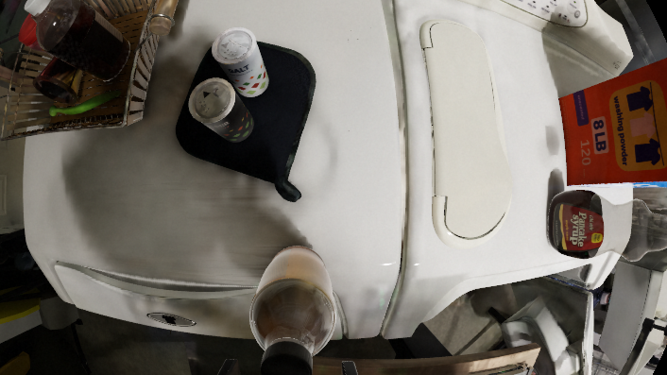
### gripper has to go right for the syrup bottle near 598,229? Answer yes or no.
Yes.

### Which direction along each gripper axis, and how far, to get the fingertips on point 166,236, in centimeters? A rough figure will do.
Left by 17 centimeters; up by 5 centimeters; forward by 18 centimeters.

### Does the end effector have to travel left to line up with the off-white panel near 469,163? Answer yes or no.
No.

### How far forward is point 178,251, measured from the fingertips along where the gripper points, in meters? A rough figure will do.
~0.18 meters.

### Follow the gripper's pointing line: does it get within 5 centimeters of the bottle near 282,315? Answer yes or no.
Yes.

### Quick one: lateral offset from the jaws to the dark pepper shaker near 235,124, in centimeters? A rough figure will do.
Left by 6 centimeters.

